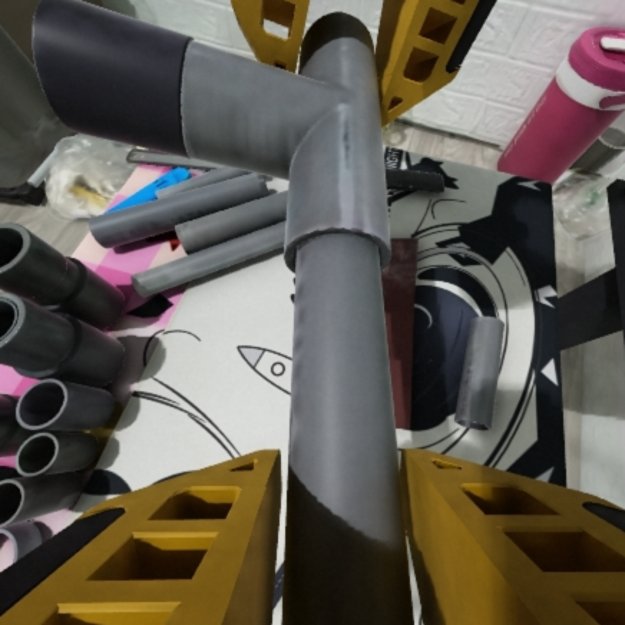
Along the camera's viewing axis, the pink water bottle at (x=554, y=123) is 52.9 cm out.
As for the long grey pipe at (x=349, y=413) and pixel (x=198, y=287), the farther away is pixel (x=198, y=287).
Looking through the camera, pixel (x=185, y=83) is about 8.4 cm away.
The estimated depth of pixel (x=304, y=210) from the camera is 8.2 cm.
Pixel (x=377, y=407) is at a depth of 6.3 cm.
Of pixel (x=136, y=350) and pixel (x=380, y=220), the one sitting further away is pixel (x=136, y=350).
